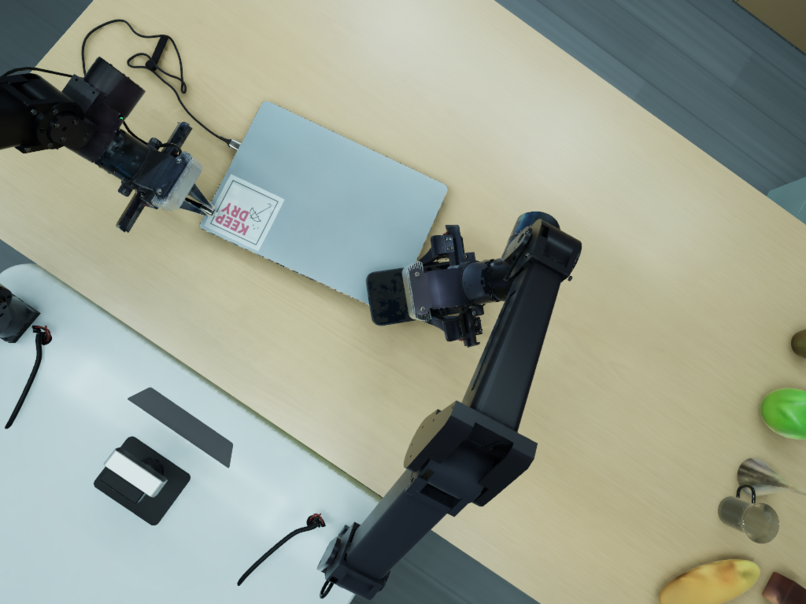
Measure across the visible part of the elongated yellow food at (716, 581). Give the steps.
Physical size ≈ 13.6 cm
Edge pixels: (670, 581), (756, 581)
Apparent size = 756 - 670 = 86 px
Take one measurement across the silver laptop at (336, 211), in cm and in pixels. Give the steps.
Physical size ≈ 32.1 cm
Edge pixels: (230, 163), (420, 250)
Apparent size = sqrt((420 - 230)^2 + (250 - 163)^2) = 209 px
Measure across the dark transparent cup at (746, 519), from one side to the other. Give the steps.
Physical size ≈ 6.0 cm
Edge pixels: (736, 530), (764, 503)
Apparent size = sqrt((764 - 736)^2 + (530 - 503)^2) = 39 px
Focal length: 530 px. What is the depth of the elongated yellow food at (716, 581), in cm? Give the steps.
Depth = focal length * physical size / apparent size = 530 * 13.6 / 86 = 83.8 cm
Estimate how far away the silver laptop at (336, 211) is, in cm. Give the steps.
Depth = focal length * physical size / apparent size = 530 * 32.1 / 209 = 81.4 cm
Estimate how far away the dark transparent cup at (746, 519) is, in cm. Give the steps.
Depth = focal length * physical size / apparent size = 530 * 6.0 / 39 = 81.5 cm
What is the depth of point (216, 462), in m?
0.786
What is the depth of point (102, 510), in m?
0.759
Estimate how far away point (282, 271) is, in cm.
82.3
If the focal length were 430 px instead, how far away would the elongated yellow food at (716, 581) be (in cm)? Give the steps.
Depth = focal length * physical size / apparent size = 430 * 13.6 / 86 = 68.0 cm
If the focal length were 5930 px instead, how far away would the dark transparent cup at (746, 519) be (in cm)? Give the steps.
Depth = focal length * physical size / apparent size = 5930 * 6.0 / 39 = 912.3 cm
